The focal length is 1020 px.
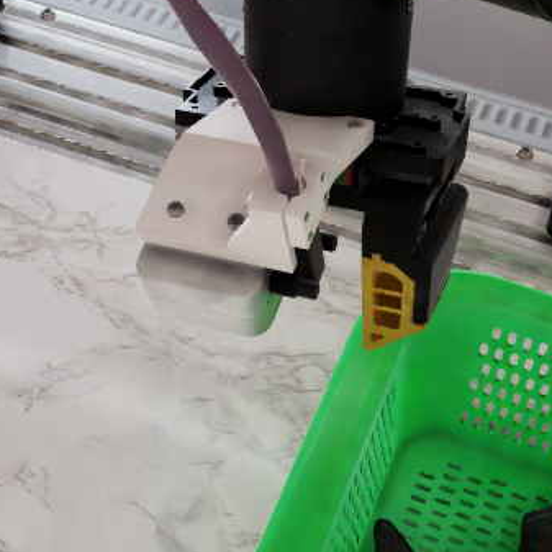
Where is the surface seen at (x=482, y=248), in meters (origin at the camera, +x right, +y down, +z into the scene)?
(0.131, -0.017, 0.652)

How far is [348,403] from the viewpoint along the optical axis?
1.443 feet

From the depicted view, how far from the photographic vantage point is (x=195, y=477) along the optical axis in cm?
52.6

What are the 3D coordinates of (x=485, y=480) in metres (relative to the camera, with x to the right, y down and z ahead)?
(0.110, 0.108, 0.530)

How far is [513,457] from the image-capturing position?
0.538 metres

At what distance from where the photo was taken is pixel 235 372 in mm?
568

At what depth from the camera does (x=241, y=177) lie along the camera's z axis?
317 millimetres

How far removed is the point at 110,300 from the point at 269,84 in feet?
0.915

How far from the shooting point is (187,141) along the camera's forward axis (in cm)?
32.8

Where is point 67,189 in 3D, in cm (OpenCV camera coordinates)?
(-13.1, -5.5, 64.7)

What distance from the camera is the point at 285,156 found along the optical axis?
0.884 feet

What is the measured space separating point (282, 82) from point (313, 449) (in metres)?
0.161

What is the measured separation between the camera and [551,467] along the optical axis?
0.533 meters

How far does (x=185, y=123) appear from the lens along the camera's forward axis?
1.188ft

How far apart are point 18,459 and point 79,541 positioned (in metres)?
0.058
